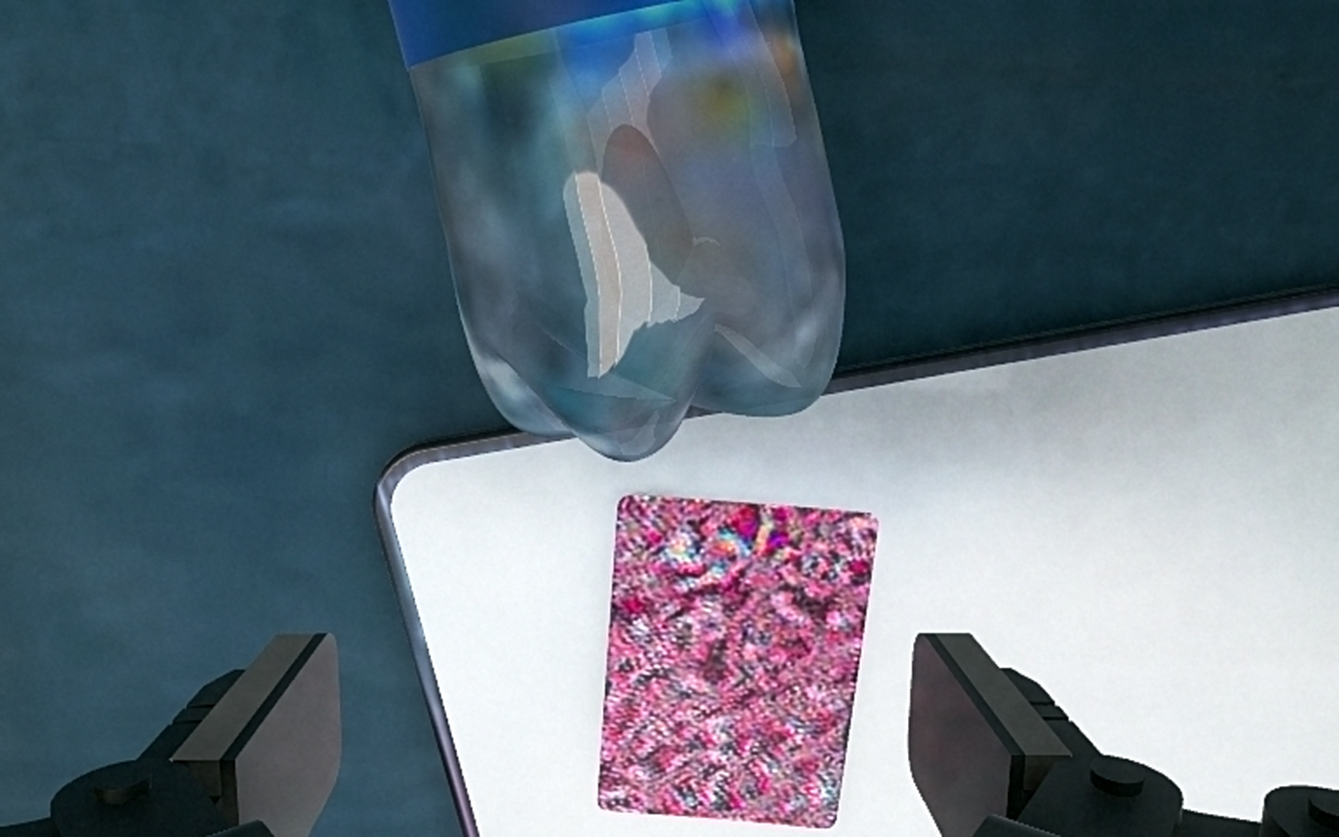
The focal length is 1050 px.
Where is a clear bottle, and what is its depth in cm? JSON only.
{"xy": [588, 154], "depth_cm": 14.6}
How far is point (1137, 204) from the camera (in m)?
0.215
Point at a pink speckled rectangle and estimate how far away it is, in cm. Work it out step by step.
Pixel: (693, 607)
Opposite edges: (606, 651), (857, 671)
Size in the image = sqrt((857 - 606)^2 + (671 - 651)^2) = 252 px
Actual size ≈ 5.7 cm
Depth = focal length * actual size / size in the image = 1050 * 5.7 / 252 = 23.8 cm
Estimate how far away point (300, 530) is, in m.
0.230
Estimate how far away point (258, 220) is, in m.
0.210
